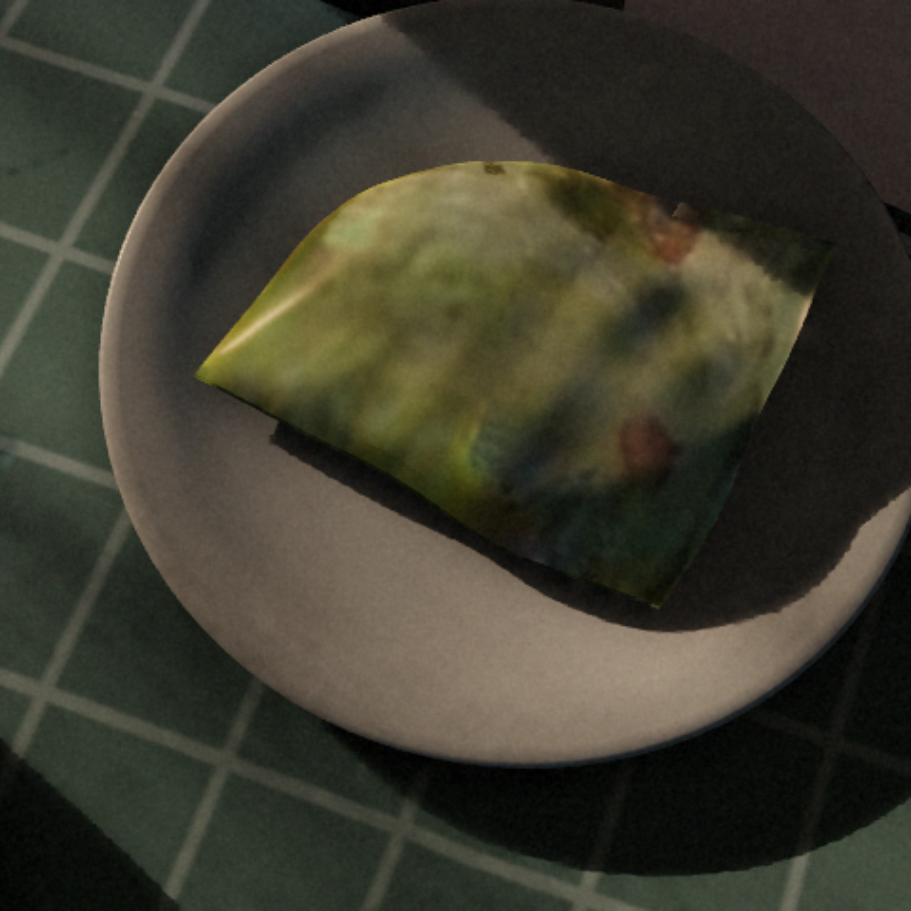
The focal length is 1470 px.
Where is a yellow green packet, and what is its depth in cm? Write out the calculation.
Pixel: (528, 361)
Opposite edges: (303, 238), (751, 432)
Span in the image = √((751 − 303)² + (432 − 238)²) = 488 px
Physical span ≈ 10.7 cm
Distance from the camera = focal length × physical span ÷ span in the image = 1470 × 10.7 ÷ 488 = 32.2 cm
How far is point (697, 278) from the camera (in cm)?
32.8
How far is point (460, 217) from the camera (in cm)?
31.9
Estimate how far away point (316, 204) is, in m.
0.34
